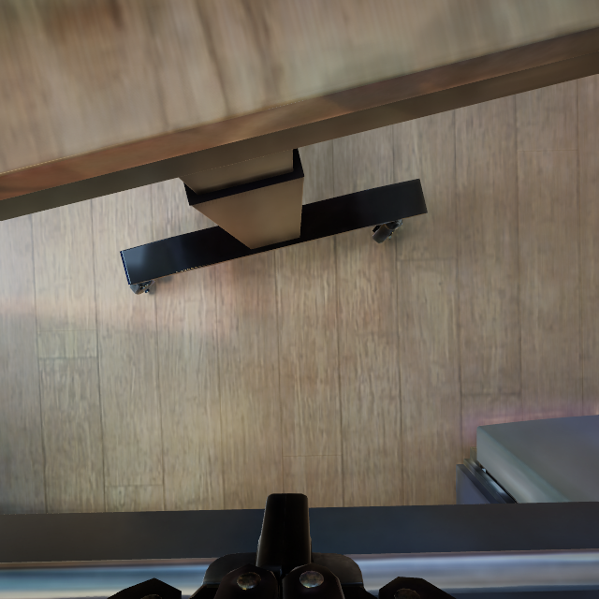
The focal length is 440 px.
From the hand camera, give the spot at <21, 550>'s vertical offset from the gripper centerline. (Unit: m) 0.081 metres down
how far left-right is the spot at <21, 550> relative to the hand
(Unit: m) 0.157 metres to the left
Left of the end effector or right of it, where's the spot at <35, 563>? left
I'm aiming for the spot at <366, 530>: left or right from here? right
